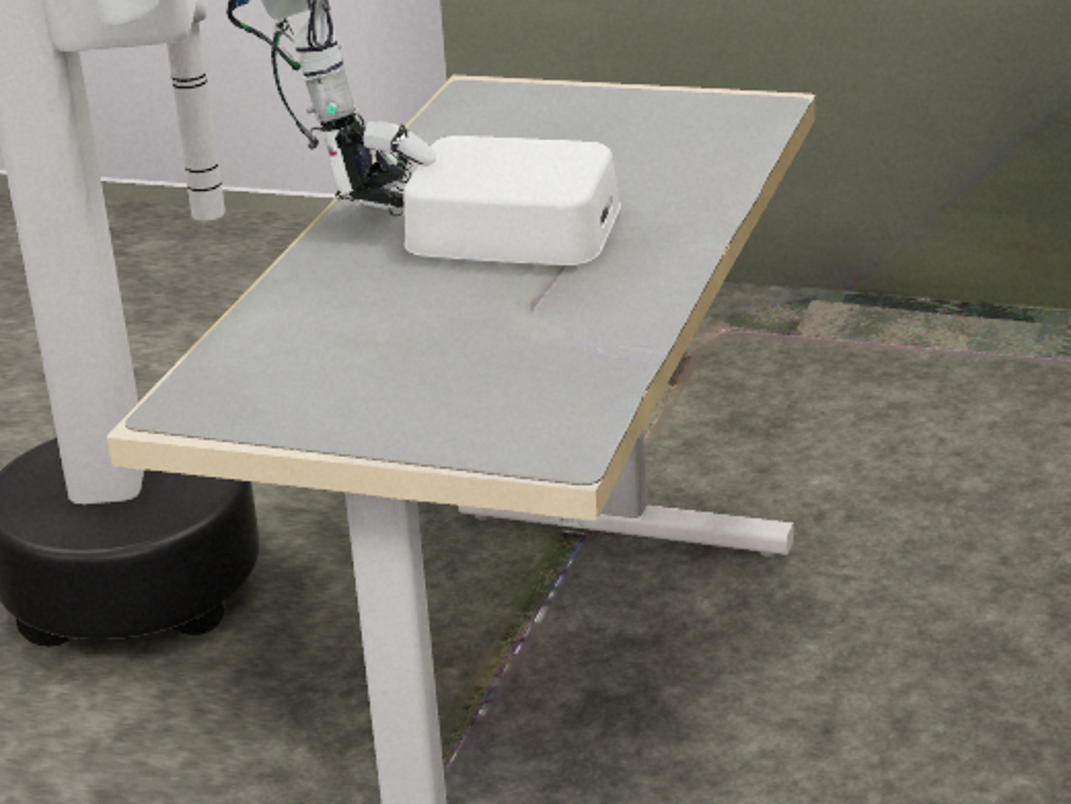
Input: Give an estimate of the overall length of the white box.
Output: Somewhere around 0.3 m.
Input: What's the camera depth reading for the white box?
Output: 3.0 m.
